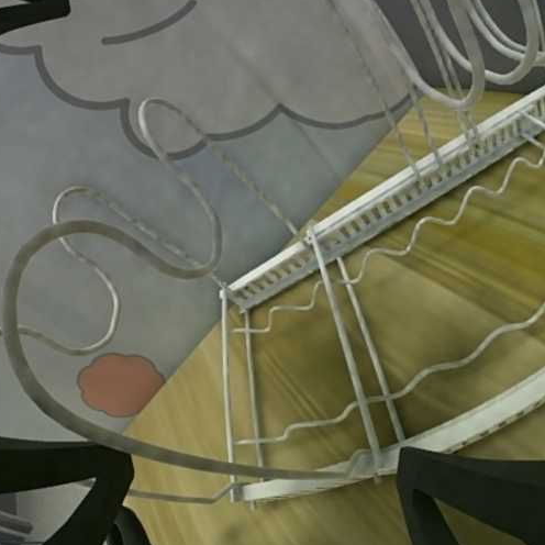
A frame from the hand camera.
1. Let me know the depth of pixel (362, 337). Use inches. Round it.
8 in
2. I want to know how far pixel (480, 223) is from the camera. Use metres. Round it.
0.19 m
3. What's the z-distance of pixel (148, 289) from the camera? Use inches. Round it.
11 in
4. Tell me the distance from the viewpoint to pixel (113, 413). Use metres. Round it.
0.30 m
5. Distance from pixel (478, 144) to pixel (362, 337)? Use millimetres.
168 mm
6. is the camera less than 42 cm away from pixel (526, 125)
Yep
